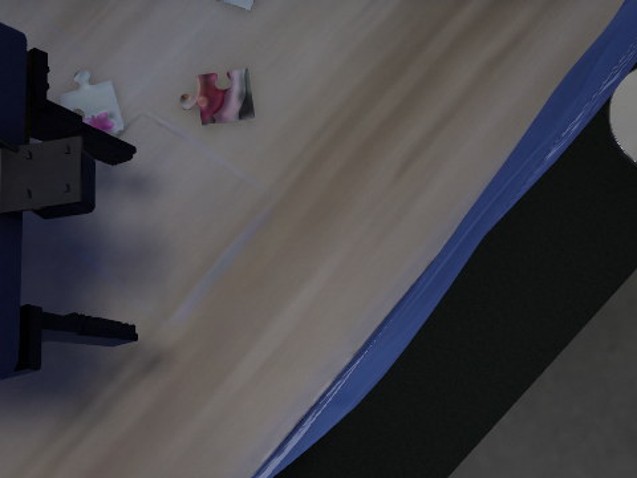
(1) What's the depth of the spot at (85, 179) in this frame?
Solution: ~389 millimeters
(2) Along the viewing direction, how far away is the spot at (154, 270)?
Solution: ~534 millimeters
(3) Given the spot at (599, 124) and the spot at (258, 129), return the one closer to the camera.
Solution: the spot at (258, 129)
(4) How far from the camera would you say the spot at (489, 340) is?
Solution: ~1277 millimeters
(5) Quick one: depth of the spot at (301, 304)?
Solution: ~533 millimeters
(6) how far is the spot at (258, 129) from the spot at (489, 340) in real life
Solution: ~787 millimeters
(7) how far away is the spot at (479, 174) from the camera in this shot
Solution: ~553 millimeters
(8) From the spot at (154, 270), how far is the spot at (85, 179)?
Solution: ~150 millimeters
